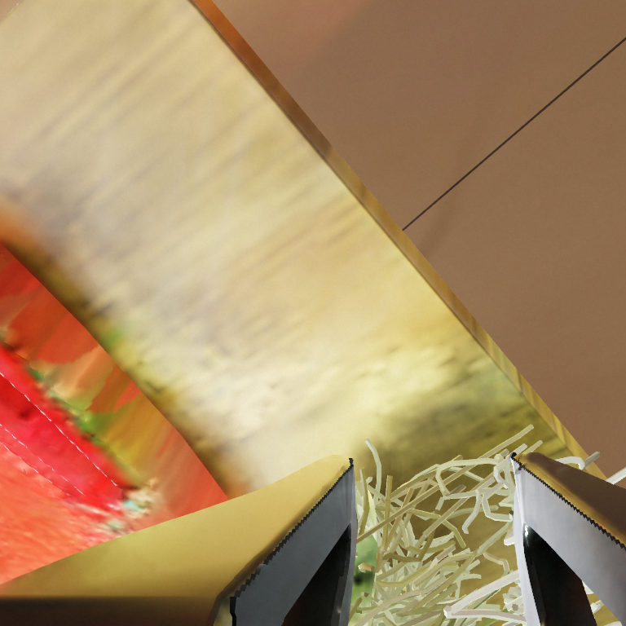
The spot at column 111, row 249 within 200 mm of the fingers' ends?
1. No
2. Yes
2. Yes
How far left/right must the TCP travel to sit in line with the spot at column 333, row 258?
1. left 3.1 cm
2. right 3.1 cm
1. left 3.1 cm
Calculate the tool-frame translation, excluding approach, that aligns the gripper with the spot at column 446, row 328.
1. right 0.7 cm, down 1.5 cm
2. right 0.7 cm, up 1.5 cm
1. right 0.7 cm, down 1.5 cm
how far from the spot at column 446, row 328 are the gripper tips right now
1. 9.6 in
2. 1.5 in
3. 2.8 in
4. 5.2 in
4. 5.2 in
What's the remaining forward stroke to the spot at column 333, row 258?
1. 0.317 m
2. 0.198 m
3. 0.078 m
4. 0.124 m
4. 0.124 m
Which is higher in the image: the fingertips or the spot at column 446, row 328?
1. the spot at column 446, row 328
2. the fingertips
1. the spot at column 446, row 328
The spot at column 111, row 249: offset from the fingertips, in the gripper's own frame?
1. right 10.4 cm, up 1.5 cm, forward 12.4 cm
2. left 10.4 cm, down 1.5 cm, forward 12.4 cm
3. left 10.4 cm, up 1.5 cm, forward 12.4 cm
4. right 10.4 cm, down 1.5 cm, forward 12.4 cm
3. left 10.4 cm, up 1.5 cm, forward 12.4 cm
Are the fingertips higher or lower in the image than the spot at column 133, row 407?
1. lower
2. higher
1. lower
